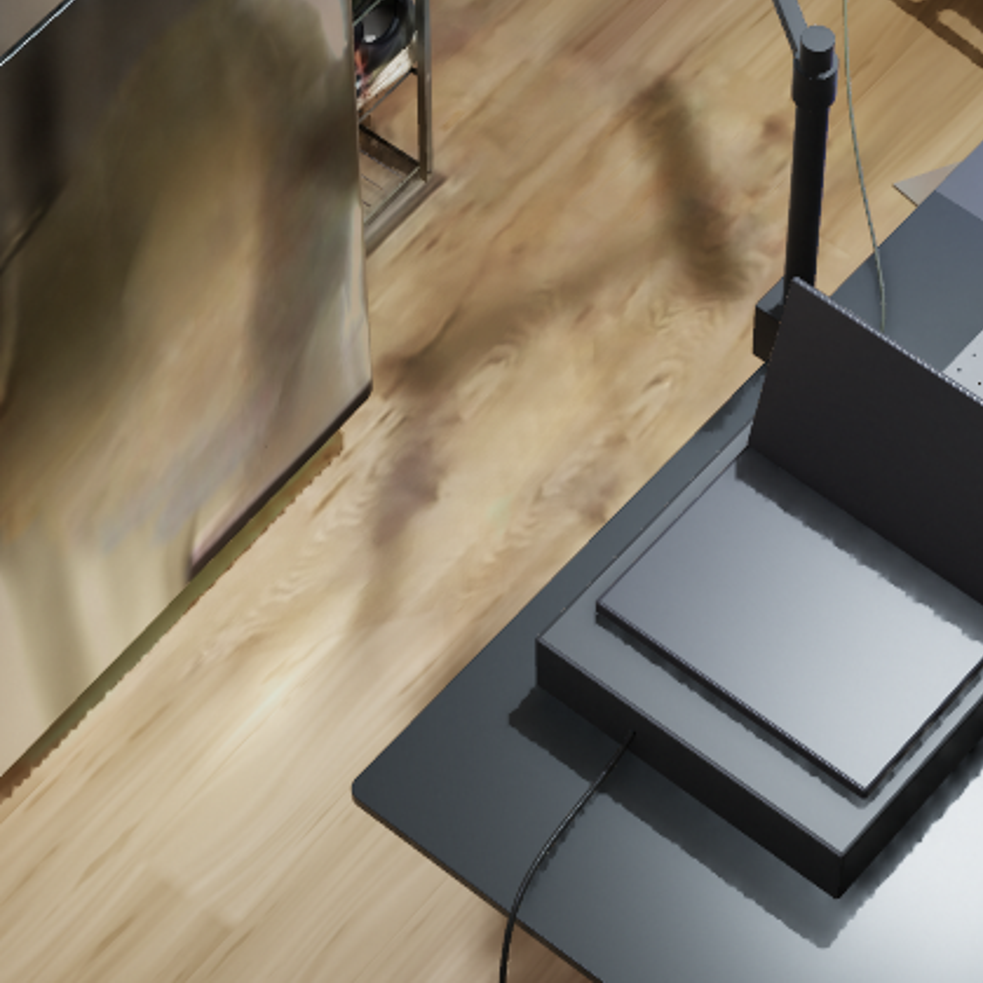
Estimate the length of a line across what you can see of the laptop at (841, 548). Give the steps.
Real size ~ 37.4 cm
Edges: (736, 708), (952, 380)
Size in the image = sqrt((952 - 736)**2 + (708 - 380)**2) = 393 px
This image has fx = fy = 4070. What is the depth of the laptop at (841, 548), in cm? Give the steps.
Depth = focal length * real size / size in the image = 4070 * 37.4 / 393 = 387.3 cm
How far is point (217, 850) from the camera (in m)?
4.742
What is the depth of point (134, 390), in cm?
441.3
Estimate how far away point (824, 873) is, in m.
3.833
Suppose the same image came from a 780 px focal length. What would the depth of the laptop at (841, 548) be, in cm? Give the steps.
Depth = focal length * real size / size in the image = 780 * 37.4 / 393 = 74.2 cm
